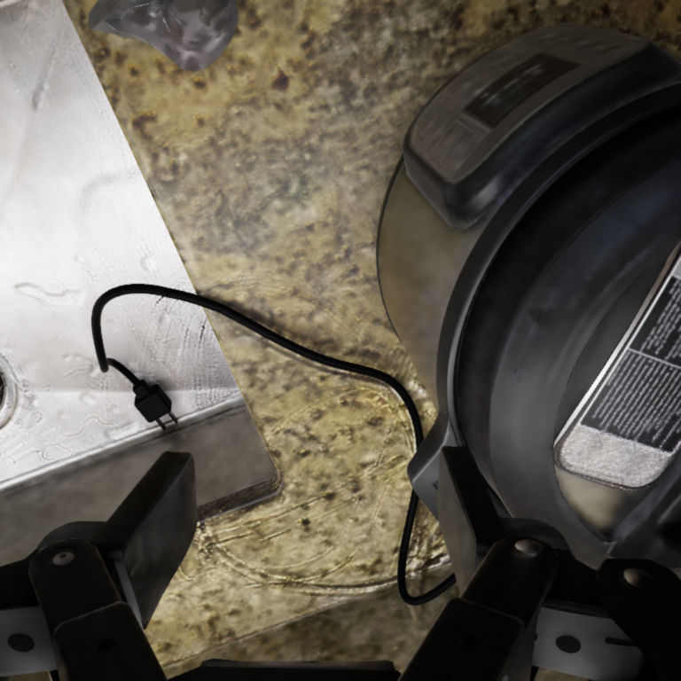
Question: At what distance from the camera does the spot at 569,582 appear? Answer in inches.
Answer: 5 inches

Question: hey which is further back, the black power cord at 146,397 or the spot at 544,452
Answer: the black power cord at 146,397

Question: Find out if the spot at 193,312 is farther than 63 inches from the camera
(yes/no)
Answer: no

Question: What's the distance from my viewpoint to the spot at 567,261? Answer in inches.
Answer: 11 inches

